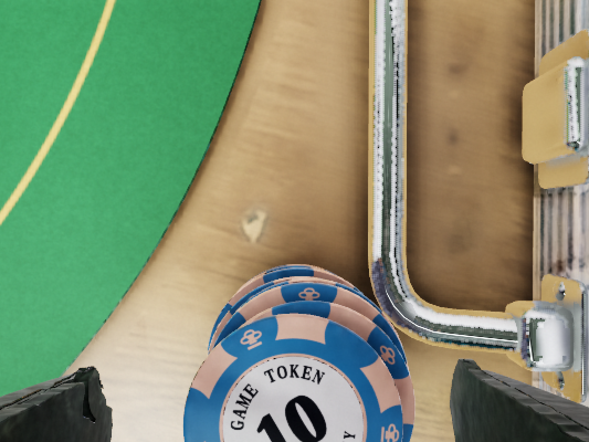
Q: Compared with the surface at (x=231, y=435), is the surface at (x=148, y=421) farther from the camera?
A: yes
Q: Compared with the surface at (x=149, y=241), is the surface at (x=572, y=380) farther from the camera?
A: no
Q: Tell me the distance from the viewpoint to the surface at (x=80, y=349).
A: about 12.7 centimetres
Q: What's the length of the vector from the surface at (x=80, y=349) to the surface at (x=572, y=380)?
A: about 11.5 centimetres
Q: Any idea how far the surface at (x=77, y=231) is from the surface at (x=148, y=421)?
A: about 5.2 centimetres
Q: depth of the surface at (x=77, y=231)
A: about 12.7 centimetres
